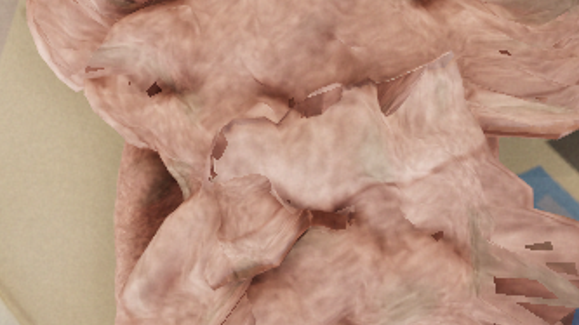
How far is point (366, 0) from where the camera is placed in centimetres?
14.6

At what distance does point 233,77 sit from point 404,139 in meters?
0.037

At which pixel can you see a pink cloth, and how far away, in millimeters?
(299, 181), 135 millimeters

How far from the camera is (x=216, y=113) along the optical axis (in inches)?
5.63

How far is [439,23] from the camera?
0.470 ft

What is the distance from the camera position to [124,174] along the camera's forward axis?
0.504 feet

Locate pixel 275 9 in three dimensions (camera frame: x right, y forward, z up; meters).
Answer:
(-0.003, 0.140, 0.031)

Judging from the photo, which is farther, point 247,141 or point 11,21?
point 11,21

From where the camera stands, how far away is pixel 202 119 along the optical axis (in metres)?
0.144

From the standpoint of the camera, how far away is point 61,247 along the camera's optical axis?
16.8cm

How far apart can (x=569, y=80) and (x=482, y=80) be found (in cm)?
2.0

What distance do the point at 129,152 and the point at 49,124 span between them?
29 millimetres

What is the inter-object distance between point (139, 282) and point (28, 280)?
0.045 meters

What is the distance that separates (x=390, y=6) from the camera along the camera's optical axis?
0.146 metres

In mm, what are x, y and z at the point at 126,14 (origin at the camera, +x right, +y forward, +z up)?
(-35, 146, 32)

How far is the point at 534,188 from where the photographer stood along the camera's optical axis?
16.5 cm

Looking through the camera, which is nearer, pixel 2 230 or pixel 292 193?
pixel 292 193
